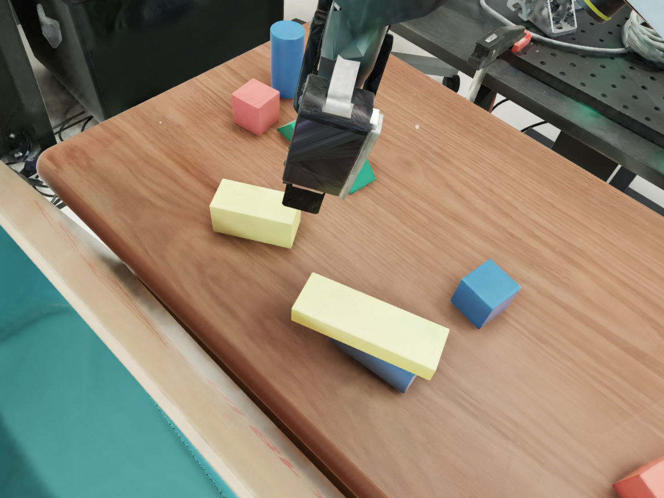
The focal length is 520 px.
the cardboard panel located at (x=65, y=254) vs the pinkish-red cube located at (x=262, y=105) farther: pinkish-red cube
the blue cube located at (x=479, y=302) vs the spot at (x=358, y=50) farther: blue cube located at (x=479, y=302)
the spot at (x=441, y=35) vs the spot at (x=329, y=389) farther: spot at (x=441, y=35)
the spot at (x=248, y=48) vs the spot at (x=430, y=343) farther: spot at (x=248, y=48)
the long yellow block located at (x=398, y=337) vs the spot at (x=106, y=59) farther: spot at (x=106, y=59)
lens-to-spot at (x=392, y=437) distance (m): 0.307
